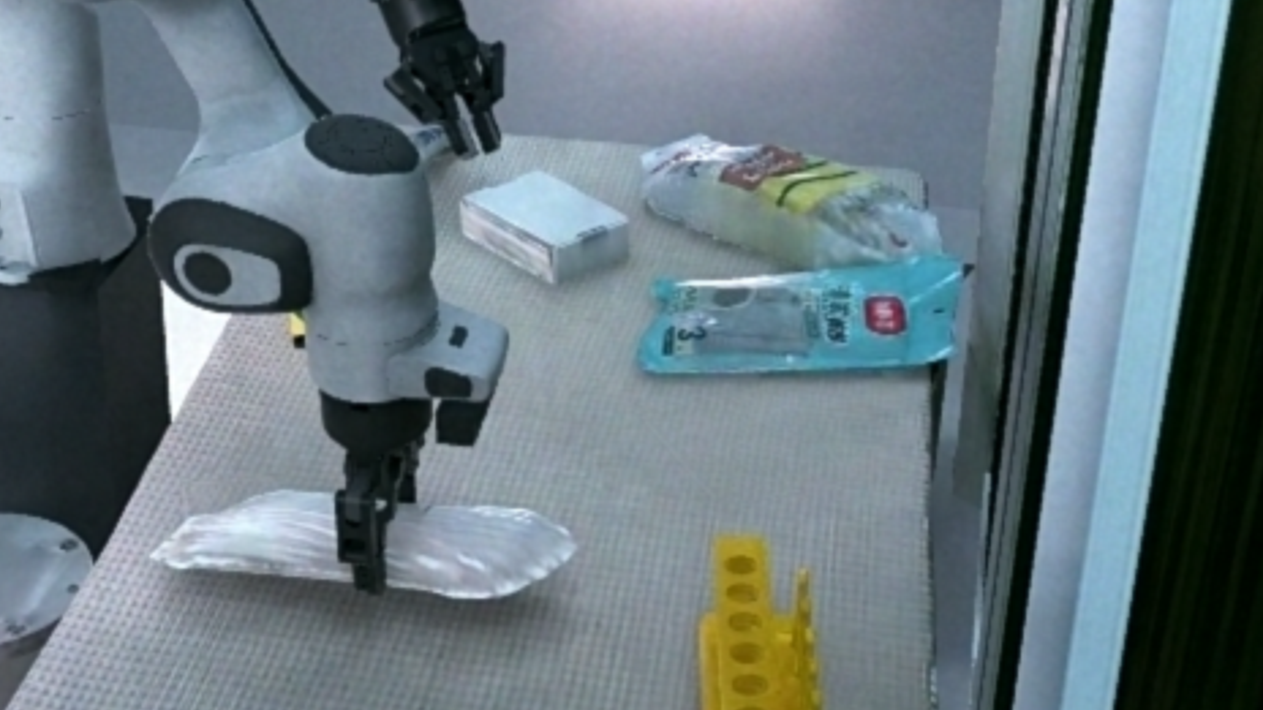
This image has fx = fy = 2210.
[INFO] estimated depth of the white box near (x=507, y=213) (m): 2.0
